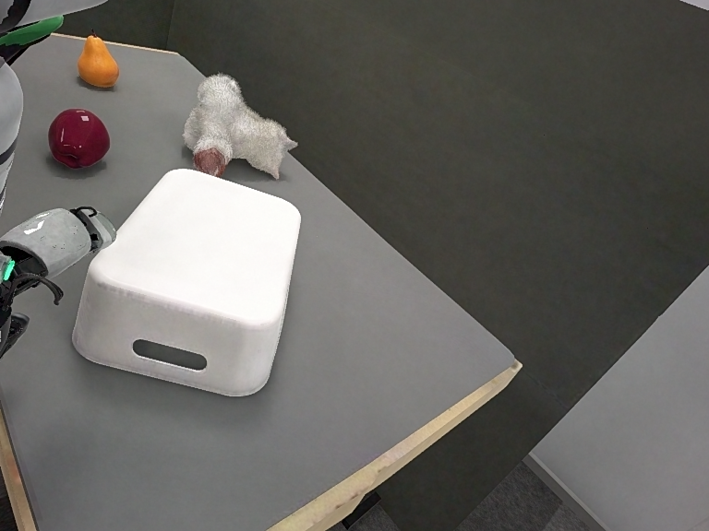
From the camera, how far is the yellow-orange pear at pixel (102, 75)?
92.2 cm.
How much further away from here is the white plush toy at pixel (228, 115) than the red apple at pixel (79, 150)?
13.4 cm.
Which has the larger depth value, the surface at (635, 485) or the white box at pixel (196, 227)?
The surface at (635, 485).
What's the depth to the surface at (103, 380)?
44.6 cm.
